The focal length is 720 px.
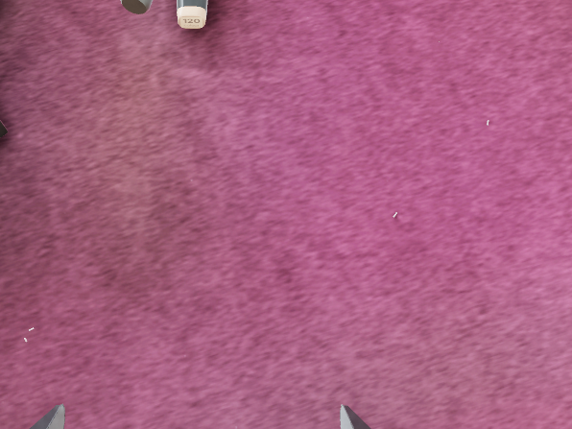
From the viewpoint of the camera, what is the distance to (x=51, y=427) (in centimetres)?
17.4

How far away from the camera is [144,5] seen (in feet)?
0.674

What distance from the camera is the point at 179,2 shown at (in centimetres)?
29.8

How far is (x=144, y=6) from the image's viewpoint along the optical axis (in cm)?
20.6
